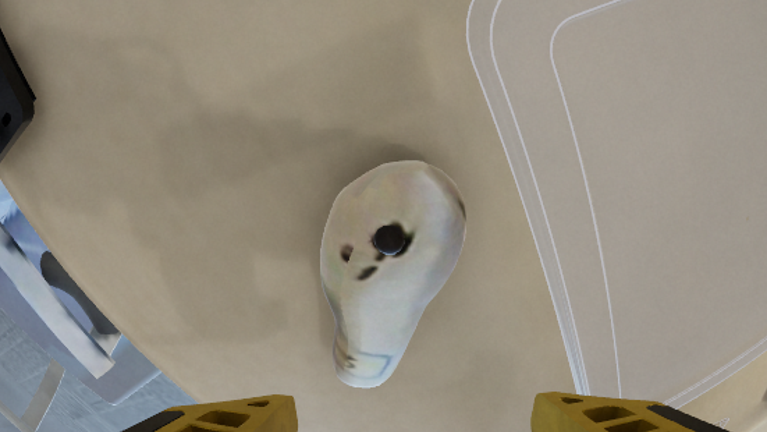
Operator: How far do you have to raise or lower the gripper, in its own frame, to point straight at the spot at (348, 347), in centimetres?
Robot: Go 2.7 centimetres down.
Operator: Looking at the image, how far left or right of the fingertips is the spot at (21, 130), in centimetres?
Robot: About 21.5 centimetres to the left.
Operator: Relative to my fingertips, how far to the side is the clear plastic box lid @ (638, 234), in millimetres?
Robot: 130 millimetres to the right, more or less.
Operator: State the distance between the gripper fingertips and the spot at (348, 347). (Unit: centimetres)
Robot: Roughly 9.0 centimetres.
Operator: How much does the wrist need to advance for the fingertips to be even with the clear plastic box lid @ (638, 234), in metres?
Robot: Roughly 0.108 metres.
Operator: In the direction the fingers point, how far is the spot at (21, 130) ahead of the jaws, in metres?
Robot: About 0.069 metres along the axis.
